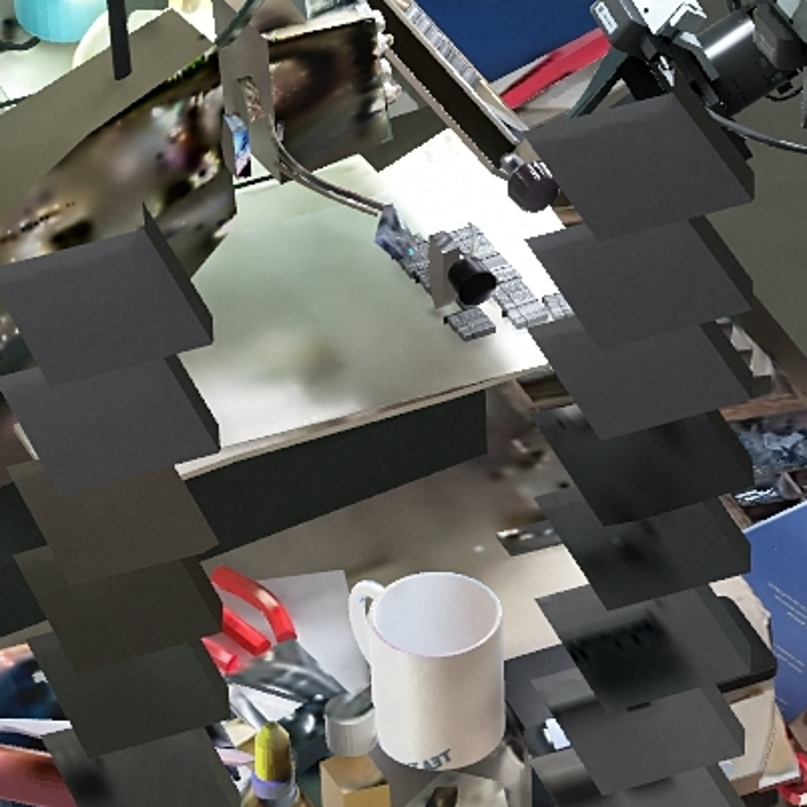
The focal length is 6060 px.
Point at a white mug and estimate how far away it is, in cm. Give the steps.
Location: (432, 707)
Edges: (371, 679), (503, 662)
Apparent size = sqrt((503 - 371)^2 + (679 - 662)^2) = 133 px
True size: about 8.1 cm
Distance from the camera = focal length * true size / apparent size = 6060 * 8.1 / 133 = 369.1 cm
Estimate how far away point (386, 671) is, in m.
3.681
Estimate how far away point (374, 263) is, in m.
3.947
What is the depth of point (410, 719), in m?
3.692
